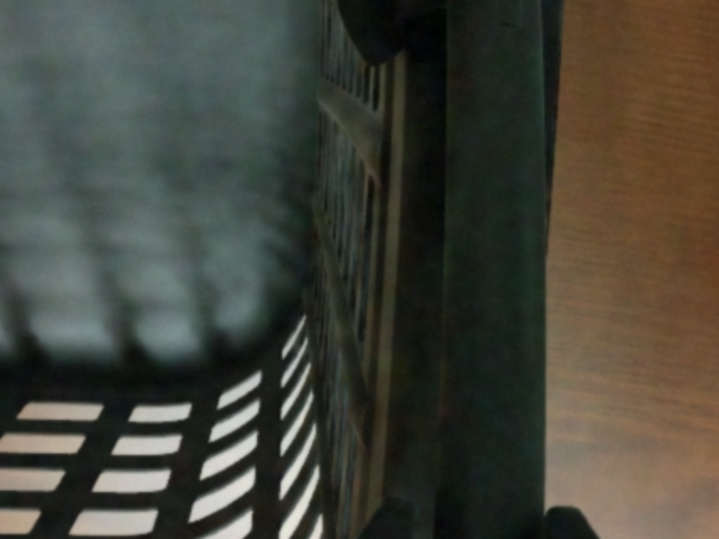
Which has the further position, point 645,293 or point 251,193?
point 645,293

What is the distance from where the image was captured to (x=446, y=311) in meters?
0.103

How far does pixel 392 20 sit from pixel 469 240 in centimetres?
2.9

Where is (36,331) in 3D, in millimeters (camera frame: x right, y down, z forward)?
(-112, 21, 379)

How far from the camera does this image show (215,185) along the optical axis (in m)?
0.368

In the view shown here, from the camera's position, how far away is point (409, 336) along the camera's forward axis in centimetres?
12.4

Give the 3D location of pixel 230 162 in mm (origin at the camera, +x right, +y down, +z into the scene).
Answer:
(-44, -37, 366)

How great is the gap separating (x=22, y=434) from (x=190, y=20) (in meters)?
0.143

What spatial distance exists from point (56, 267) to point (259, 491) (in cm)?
13.9

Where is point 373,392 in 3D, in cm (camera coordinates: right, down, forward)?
(0.2, 1.7, 14.4)

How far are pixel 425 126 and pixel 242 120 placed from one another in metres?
0.251

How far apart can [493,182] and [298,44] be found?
26.2 cm

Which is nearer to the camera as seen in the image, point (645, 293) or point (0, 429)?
point (0, 429)

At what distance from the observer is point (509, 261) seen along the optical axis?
102 mm

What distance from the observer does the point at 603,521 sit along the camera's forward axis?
42.0cm

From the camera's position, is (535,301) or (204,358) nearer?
(535,301)

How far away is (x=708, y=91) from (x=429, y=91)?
0.297 m

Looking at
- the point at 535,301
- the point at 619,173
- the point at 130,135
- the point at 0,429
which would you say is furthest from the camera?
the point at 619,173

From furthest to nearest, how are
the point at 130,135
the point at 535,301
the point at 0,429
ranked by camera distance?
the point at 130,135
the point at 0,429
the point at 535,301

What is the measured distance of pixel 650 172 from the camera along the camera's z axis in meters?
0.391

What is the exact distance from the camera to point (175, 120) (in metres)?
0.363

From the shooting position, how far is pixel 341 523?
17.5cm

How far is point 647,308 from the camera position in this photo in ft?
1.318
